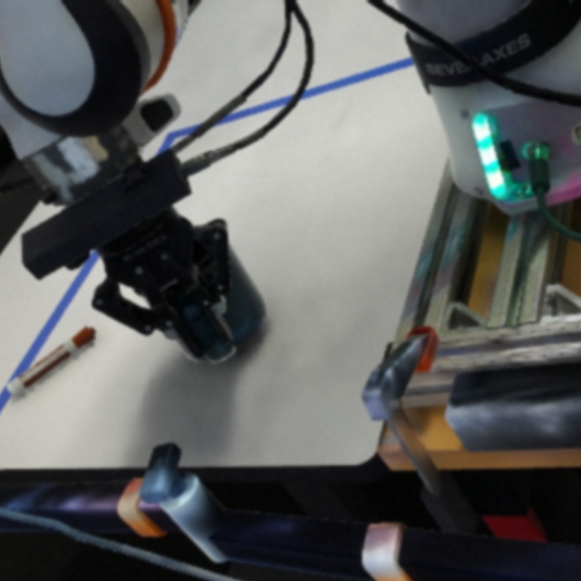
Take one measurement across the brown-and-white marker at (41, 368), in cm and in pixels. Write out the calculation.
Real span ≈ 9.3 cm
Edge pixels: (9, 392), (75, 344)
Span in pixels = √((75 − 9)² + (392 − 344)²) = 82 px
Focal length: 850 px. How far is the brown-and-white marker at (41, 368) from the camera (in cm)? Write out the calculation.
Depth = focal length × real span ÷ span in pixels = 850 × 9.3 ÷ 82 = 96.4 cm
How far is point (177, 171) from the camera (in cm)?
58.7
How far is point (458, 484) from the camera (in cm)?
64.7
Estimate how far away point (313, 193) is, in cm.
96.0
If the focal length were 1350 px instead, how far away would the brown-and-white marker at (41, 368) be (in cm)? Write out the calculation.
Depth = focal length × real span ÷ span in pixels = 1350 × 9.3 ÷ 82 = 153.1 cm
